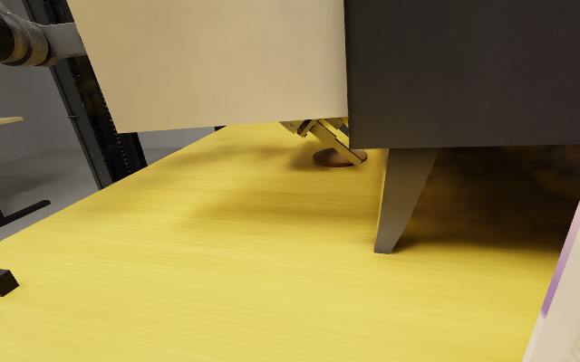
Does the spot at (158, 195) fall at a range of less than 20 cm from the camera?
no
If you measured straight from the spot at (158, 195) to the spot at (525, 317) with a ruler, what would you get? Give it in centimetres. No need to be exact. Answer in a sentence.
A string stretched from the spot at (158, 195) to the spot at (525, 317) would measure 44 cm.
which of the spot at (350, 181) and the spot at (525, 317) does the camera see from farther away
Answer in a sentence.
Of the spot at (350, 181) and the spot at (525, 317), the one with the larger depth is the spot at (350, 181).
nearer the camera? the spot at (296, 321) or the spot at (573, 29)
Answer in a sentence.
Of the spot at (573, 29) and the spot at (296, 321), the one nearer the lens is the spot at (573, 29).
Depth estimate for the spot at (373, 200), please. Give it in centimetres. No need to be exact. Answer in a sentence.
The image puts the spot at (373, 200) at a depth of 34 cm.
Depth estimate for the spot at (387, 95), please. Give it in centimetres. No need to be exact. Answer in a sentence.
From the viewpoint of this photo, the spot at (387, 95) is 18 cm away.
